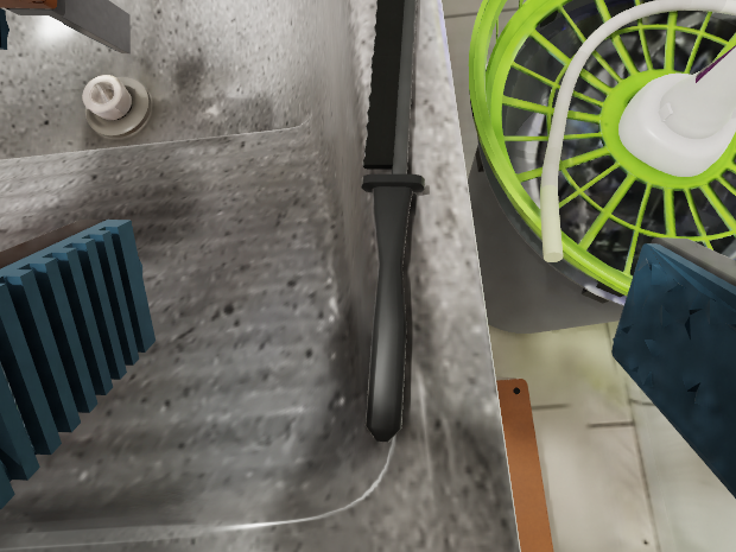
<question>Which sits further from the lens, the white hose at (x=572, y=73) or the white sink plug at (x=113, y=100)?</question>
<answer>The white hose</answer>
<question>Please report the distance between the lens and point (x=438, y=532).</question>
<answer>12.8 cm</answer>
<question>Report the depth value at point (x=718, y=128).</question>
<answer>40.1 cm</answer>
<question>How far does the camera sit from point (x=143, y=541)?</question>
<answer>13.4 cm</answer>
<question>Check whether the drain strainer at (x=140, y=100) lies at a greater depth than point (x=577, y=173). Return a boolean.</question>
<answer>False</answer>
